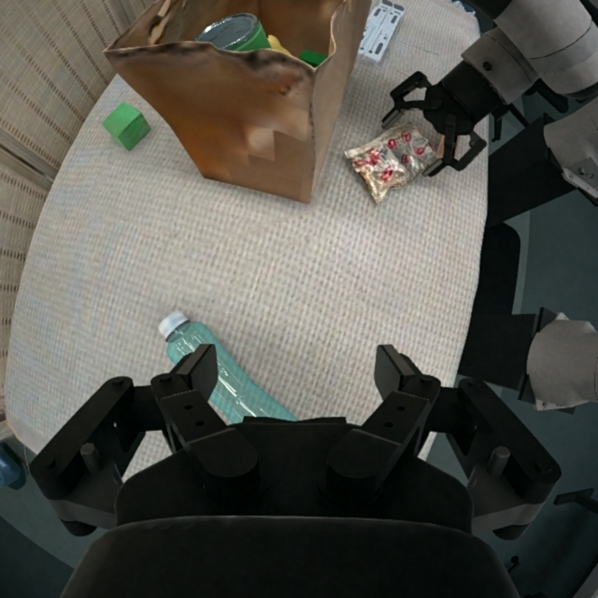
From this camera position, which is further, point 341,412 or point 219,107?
point 341,412

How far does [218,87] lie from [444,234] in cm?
36.5

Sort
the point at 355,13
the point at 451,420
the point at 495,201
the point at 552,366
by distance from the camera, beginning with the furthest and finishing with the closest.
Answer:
the point at 495,201 → the point at 552,366 → the point at 355,13 → the point at 451,420

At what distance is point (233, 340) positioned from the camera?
14.83 inches

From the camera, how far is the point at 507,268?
102.9 cm

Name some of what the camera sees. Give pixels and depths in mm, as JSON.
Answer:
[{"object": "green block", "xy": [122, 130], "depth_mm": 335}]

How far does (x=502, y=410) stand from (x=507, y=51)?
1.229 feet

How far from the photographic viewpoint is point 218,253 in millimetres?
382

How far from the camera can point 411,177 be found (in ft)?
1.27

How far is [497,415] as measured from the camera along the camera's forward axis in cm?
7.5

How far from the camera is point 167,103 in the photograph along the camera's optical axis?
213mm

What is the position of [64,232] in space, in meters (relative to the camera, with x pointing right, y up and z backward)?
(-0.374, 0.106, -0.366)

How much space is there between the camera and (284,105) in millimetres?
188

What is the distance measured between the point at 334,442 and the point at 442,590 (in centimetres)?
5.8

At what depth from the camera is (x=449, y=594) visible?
15mm

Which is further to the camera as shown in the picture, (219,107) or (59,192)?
(59,192)

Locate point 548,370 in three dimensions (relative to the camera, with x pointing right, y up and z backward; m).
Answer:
(0.408, -0.117, -0.361)

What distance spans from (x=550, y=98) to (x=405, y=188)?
1.31 metres
